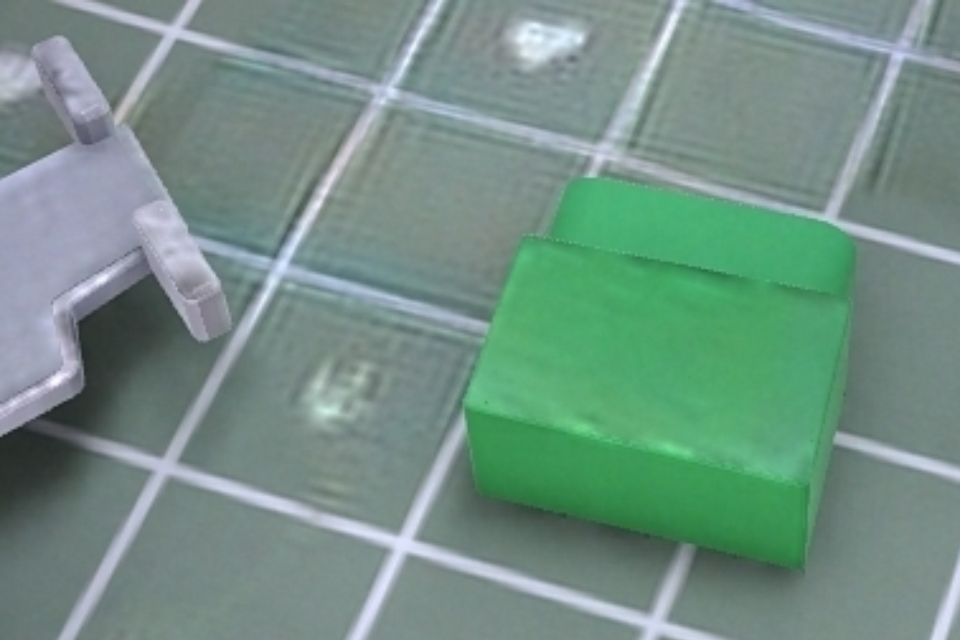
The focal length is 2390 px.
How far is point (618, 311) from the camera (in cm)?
42.5
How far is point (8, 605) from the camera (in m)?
0.423
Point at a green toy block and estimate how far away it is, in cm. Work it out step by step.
Location: (730, 394)
Edges: (493, 320), (843, 402)
Size in the image = sqrt((843 - 493)^2 + (402 - 320)^2) = 359 px
True size ≈ 6.4 cm
Distance from the camera = focal length * true size / size in the image = 2390 * 6.4 / 359 = 42.6 cm
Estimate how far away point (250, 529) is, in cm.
43.3
